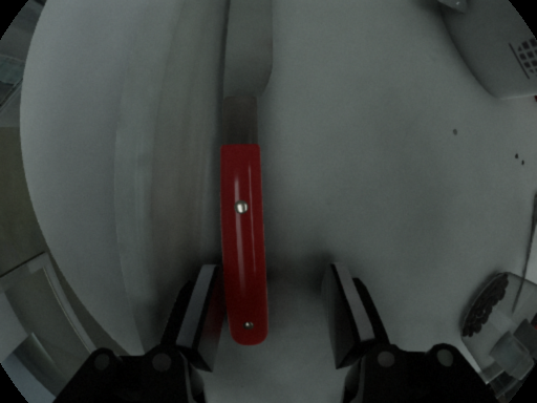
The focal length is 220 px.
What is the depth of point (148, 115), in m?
0.05
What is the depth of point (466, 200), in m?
0.08
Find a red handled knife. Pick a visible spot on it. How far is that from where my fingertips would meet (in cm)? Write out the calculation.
Where the fingertips would meet: at (273, 274), depth ≈ 8.5 cm
Red handled knife: at (235, 202), depth ≈ 6.8 cm
Forward = object depth - fingertip depth = 6.8 - 8.5 = -1.7 cm
Right of the fingertips ≈ -1.3 cm
Down from the fingertips ≈ -3.0 cm
Straight-line distance = sqrt(forward^2 + right^2 + down^2) = sqrt((-1.7)^2 + (-1.3)^2 + (-3.0)^2) = 3.7 cm
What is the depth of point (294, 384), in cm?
10.5
